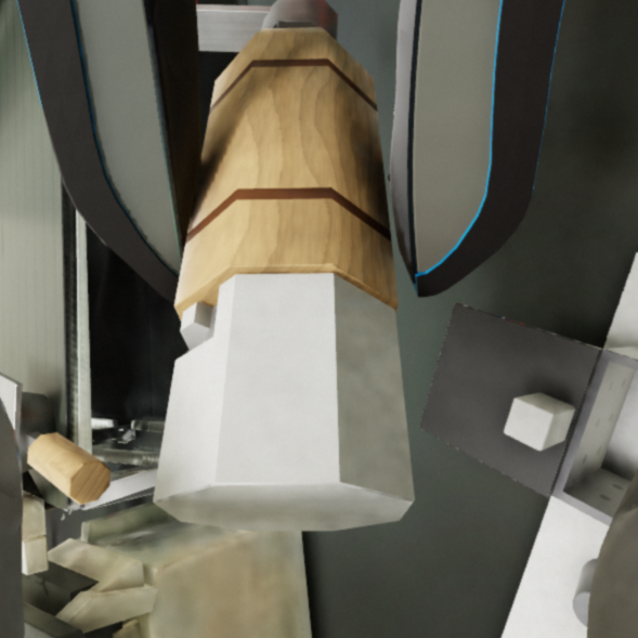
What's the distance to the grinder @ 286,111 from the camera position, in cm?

10.9 centimeters

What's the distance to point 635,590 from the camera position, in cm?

7.3 centimeters

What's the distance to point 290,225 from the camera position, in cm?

9.1 centimeters

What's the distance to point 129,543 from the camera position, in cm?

33.0 centimeters

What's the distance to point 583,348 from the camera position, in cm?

17.7 centimeters

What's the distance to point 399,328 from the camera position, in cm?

30.5 centimeters

